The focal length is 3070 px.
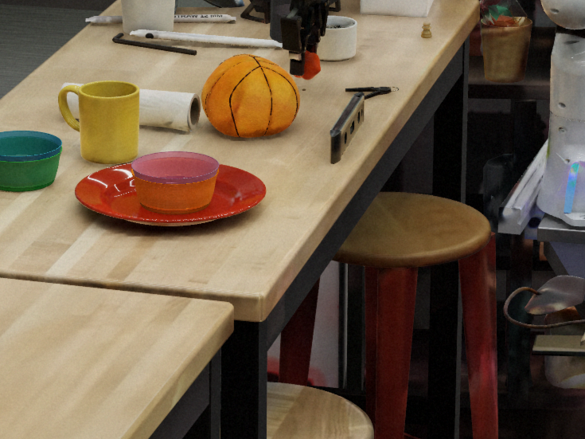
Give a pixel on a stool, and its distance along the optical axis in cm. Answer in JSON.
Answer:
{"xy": [415, 232], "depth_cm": 504.6}

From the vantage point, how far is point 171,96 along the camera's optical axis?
448.2cm

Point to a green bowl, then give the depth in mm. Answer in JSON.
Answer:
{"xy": [41, 170], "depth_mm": 4214}

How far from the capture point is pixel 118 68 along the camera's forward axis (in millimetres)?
4801

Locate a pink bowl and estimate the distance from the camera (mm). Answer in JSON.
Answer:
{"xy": [161, 166], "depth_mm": 4197}

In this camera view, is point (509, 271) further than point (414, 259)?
Yes

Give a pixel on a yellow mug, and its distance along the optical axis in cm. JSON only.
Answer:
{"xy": [99, 123], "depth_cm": 431.7}

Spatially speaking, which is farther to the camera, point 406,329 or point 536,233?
point 406,329

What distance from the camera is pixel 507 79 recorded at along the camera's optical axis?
5.623 metres

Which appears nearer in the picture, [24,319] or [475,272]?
[24,319]

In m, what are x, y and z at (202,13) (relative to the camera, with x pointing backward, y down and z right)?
(-5.120, -0.344, -0.150)

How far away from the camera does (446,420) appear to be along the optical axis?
5.422 m

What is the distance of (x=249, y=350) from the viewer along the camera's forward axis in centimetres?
389.5

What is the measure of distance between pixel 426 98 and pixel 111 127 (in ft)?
2.488

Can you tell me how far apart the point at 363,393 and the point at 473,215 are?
0.508 metres

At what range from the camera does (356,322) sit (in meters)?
5.775

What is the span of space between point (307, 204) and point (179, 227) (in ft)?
0.650

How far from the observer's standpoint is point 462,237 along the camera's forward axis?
5022 millimetres

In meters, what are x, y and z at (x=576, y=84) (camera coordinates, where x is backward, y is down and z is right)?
(-4.238, -0.187, 0.393)

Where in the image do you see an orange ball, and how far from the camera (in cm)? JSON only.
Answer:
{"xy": [241, 88], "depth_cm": 442.0}

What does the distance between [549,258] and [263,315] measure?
578 millimetres

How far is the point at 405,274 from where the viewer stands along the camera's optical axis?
16.219ft
